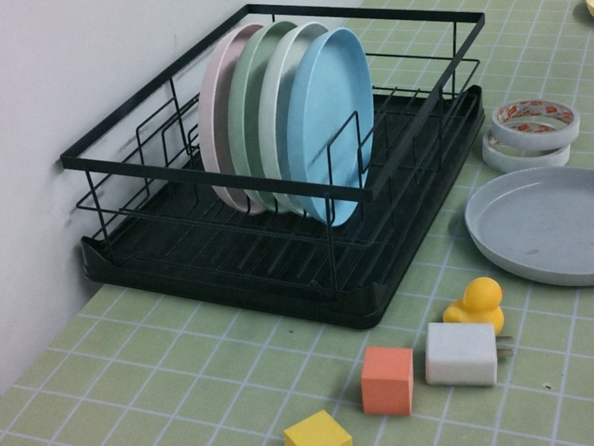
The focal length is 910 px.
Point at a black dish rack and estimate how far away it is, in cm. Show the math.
Location: (427, 164)
Opposite edges: (60, 157), (460, 172)
Size in pixels = √((460 − 60)² + (172 − 157)²) = 400 px
True size ≈ 39.5 cm
Distance from the camera = focal length × true size / size in pixels = 910 × 39.5 / 400 = 89.9 cm
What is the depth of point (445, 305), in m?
0.774
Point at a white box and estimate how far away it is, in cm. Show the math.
Location: (477, 366)
Opposite edges: (469, 385), (470, 323)
Size in pixels = √((470 − 469)² + (385 − 323)²) = 62 px
True size ≈ 4.9 cm
Distance from the camera = focal length × true size / size in pixels = 910 × 4.9 / 62 = 71.9 cm
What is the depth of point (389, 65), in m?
1.221
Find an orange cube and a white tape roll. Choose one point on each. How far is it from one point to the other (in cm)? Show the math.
Orange cube: pixel (388, 396), depth ≈ 66.0 cm
White tape roll: pixel (510, 133), depth ≈ 95.2 cm
Gap across the image ≈ 26.9 cm
Depth gap = 95.2 − 66.0 = 29.2 cm
Total distance = √(gap across the image² + depth gap²) = √(26.9² + 29.2²) = 39.7 cm
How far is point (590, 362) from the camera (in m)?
0.699
